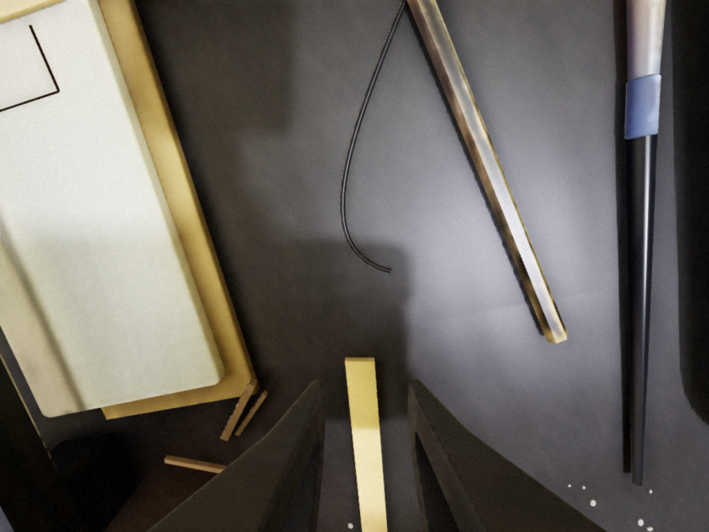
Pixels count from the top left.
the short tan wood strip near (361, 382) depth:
5.3in.
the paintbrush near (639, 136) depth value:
4.2in.
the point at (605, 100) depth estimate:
4.4in.
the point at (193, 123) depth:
4.7in.
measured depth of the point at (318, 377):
5.5in.
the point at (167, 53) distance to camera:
4.6in.
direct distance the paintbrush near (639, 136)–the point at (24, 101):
7.3in.
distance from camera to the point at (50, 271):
4.9in.
